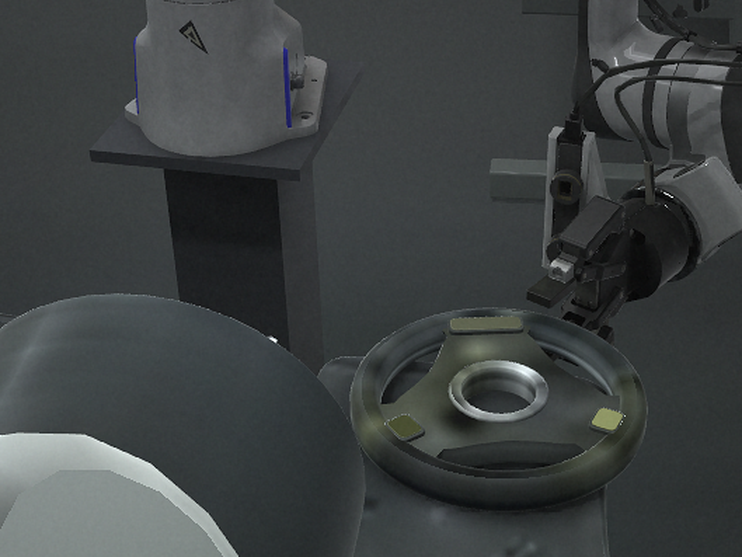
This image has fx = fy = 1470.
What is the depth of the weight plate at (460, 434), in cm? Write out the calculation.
Actual size ≈ 20.5 cm
Opposite edges: (350, 400), (646, 419)
Size in pixels = √((646 - 350)² + (419 - 400)²) = 297 px
Depth = focal length · actual size / size in pixels = 1470 · 20.5 / 297 = 101.5 cm
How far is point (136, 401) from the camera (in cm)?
42.6
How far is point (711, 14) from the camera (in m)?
2.141
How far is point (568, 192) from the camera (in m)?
1.253
